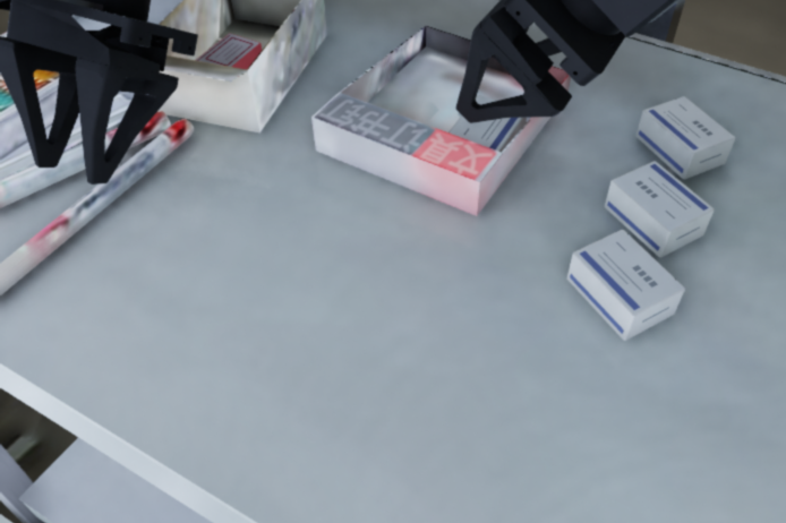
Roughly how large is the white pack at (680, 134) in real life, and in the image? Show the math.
Physical span ≈ 6.4 cm
Edge pixels: (648, 108), (719, 166)
Span in the image = √((719 − 648)² + (166 − 108)²) = 92 px
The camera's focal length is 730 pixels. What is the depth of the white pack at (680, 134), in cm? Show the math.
Distance = focal length × physical span / span in the image = 730 × 6.4 / 92 = 50.8 cm
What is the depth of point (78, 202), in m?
0.46
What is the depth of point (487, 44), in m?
0.40
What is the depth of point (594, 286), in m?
0.42
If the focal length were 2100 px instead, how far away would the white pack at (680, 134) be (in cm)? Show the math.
Distance = focal length × physical span / span in the image = 2100 × 6.4 / 92 = 146.1 cm
